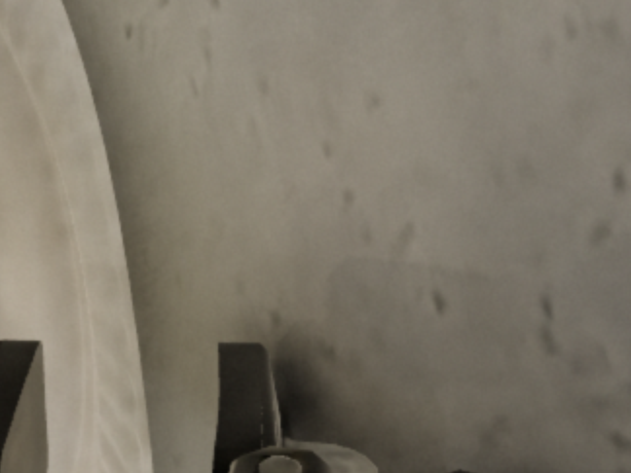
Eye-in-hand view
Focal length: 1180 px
**Find out if the spot at (371, 269) is farther than 28 centimeters from the camera**
No

**What depth does the camera see the spot at (115, 183) at in centimetres?**
19.9 centimeters

**Of the two, the spot at (394, 446) and the spot at (197, 205), which one is farther back?**
The spot at (197, 205)

**How far is the spot at (495, 423) from where the picture was taken in centimetres?**
13.9 centimeters

**how far away is the spot at (115, 183) from the spot at (394, 446)
[centimetres]**
7.3 centimeters

**Does the spot at (386, 378) sit beyond the 26 centimeters mark from the camera?**
No

